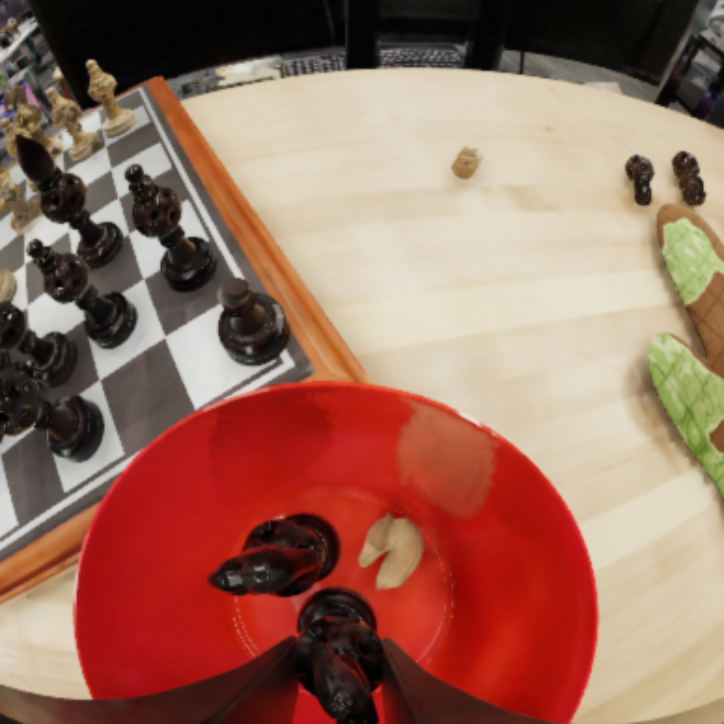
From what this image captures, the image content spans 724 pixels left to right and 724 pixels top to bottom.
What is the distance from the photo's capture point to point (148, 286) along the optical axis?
0.575 feet

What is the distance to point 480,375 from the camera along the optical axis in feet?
0.601

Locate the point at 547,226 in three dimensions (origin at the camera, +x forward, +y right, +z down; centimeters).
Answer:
(22.3, 12.0, -8.8)

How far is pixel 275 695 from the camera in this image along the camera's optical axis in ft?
0.197

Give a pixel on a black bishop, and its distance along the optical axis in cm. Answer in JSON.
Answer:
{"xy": [56, 193], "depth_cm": 13.3}

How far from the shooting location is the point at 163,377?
157mm

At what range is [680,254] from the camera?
0.664ft

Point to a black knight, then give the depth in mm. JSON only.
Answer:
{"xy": [353, 650], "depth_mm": 78}

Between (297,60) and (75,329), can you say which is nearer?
(75,329)

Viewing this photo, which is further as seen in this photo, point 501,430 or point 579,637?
point 501,430

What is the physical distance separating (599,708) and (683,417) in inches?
6.44

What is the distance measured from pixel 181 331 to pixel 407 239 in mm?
130

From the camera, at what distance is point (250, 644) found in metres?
0.132

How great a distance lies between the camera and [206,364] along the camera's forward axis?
16.0cm

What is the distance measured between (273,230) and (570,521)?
0.204 m

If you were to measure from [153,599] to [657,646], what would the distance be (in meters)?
0.244

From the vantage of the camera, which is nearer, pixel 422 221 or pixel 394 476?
pixel 394 476

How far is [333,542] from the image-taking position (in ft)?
0.464

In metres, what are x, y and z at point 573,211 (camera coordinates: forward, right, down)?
(0.230, 0.147, -0.105)
